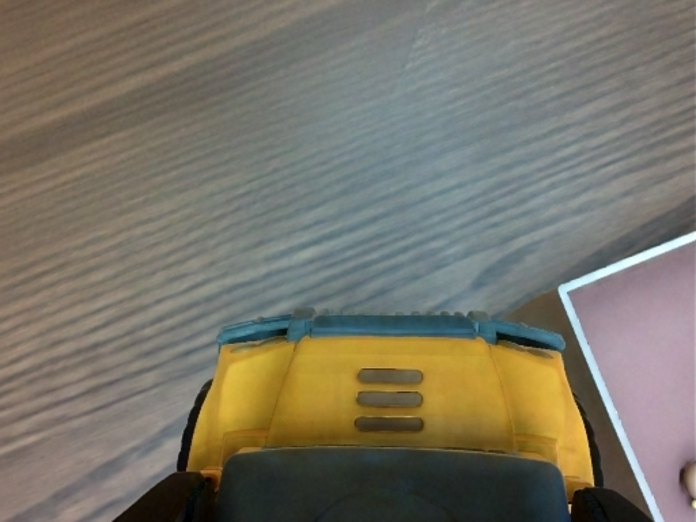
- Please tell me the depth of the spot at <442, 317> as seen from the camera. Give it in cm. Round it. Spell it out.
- Twelve centimetres
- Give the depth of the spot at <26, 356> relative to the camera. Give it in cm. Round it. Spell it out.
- Twenty-five centimetres
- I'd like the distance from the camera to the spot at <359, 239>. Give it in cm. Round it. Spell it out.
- Twenty-five centimetres
